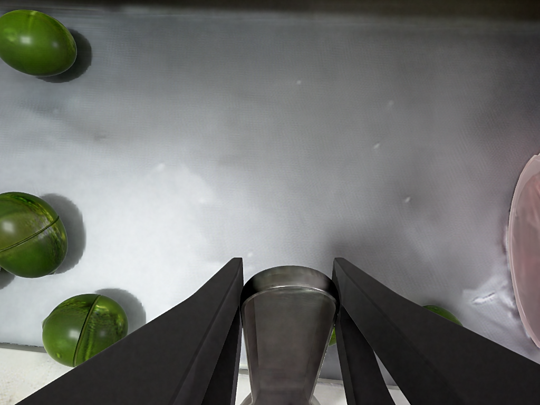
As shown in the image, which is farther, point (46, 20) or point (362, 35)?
point (362, 35)

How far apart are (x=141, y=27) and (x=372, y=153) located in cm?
22.2

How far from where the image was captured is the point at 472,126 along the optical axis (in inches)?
11.77

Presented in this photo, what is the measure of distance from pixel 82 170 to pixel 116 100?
0.06m

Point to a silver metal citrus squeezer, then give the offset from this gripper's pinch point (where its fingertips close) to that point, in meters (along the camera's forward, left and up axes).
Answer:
(272, 312), offset (-0.001, 0.005, -0.011)

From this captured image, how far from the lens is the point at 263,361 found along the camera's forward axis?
14.0cm

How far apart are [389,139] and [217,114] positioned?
0.471 ft

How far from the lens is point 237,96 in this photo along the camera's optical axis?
301mm

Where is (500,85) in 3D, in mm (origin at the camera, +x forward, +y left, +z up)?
(302, -193, 98)

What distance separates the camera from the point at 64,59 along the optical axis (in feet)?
0.91

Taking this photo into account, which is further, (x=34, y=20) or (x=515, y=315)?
(x=515, y=315)

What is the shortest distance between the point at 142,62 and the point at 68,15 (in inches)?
3.03

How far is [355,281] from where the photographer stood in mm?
83

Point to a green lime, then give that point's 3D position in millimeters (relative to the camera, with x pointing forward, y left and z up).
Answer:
(32, 45), at (263, 173, 115)

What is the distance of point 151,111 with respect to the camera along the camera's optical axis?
0.981 ft

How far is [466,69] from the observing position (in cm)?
30.4

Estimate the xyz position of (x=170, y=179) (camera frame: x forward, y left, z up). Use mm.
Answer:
(294, 81, 19)

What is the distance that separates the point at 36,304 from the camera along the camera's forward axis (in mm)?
284

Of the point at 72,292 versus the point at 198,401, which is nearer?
the point at 198,401
